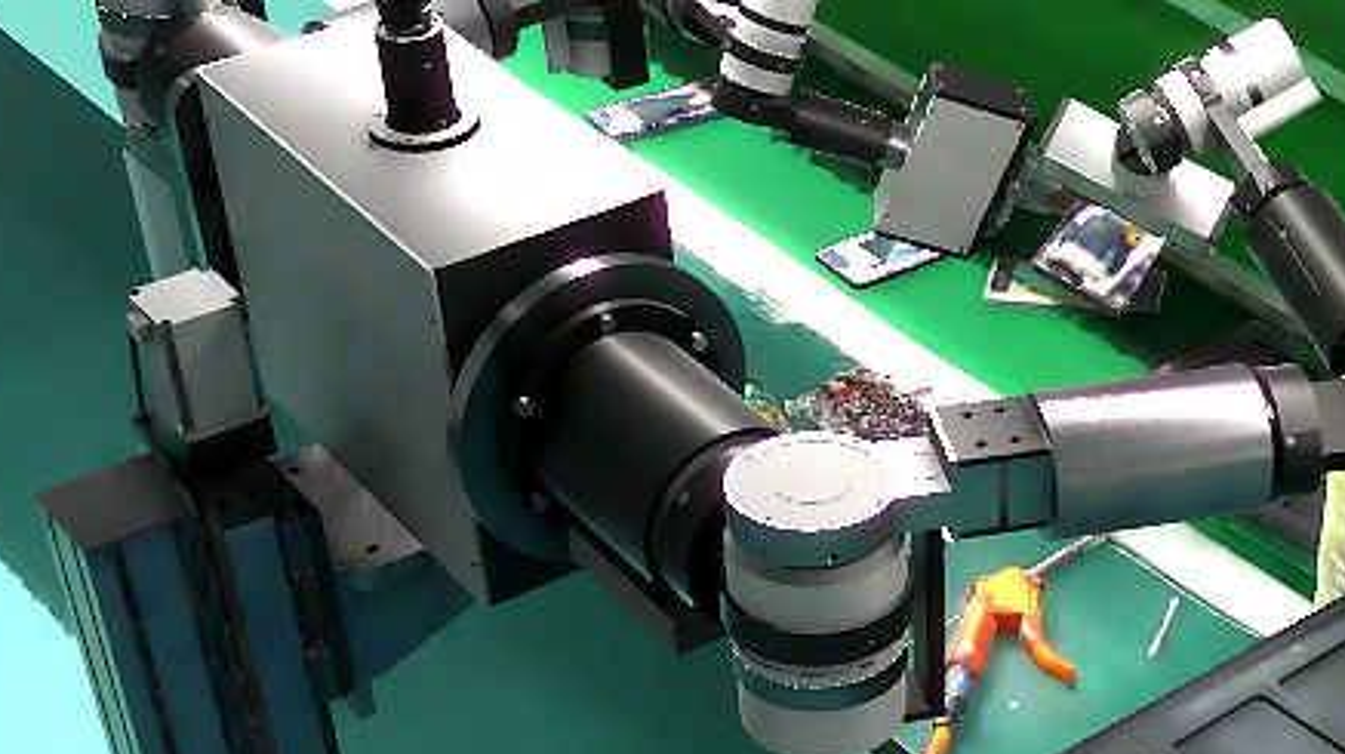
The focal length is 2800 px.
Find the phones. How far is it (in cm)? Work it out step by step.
Pixel: (1118, 256)
Endpoints: (1055, 230), (1142, 280)
Size in pixels = sqrt((1142 - 1055)**2 + (280 - 230)**2) = 100 px
Physical size ~ 7.9 cm
Depth = focal length * physical size / size in pixels = 2800 * 7.9 / 100 = 221.2 cm
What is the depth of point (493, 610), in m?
3.450
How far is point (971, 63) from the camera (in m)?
2.970
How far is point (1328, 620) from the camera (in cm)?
192.1
